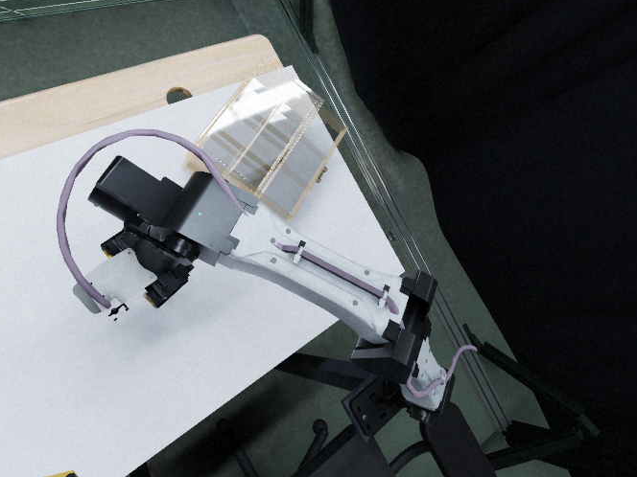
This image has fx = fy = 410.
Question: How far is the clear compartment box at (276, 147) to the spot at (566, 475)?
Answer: roughly 192.0 centimetres

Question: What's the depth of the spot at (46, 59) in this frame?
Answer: roughly 118.2 centimetres

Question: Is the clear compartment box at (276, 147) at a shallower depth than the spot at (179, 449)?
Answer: yep

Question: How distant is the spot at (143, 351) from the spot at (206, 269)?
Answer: roughly 15.8 centimetres

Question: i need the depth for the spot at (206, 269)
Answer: roughly 67.9 centimetres

